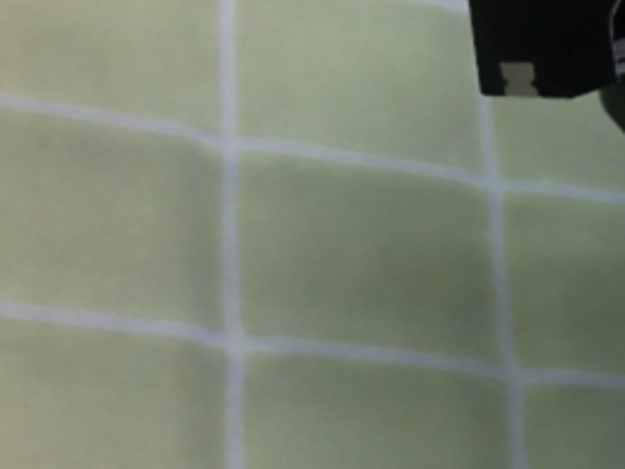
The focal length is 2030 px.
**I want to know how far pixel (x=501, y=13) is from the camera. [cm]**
approximately 27.9 cm

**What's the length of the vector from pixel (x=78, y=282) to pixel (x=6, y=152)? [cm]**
approximately 2.5 cm

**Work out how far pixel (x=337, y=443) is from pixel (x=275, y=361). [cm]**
approximately 1.7 cm

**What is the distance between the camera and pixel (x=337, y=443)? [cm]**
approximately 31.8 cm

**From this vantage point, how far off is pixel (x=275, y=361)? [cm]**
approximately 32.2 cm

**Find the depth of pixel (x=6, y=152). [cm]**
approximately 32.9 cm

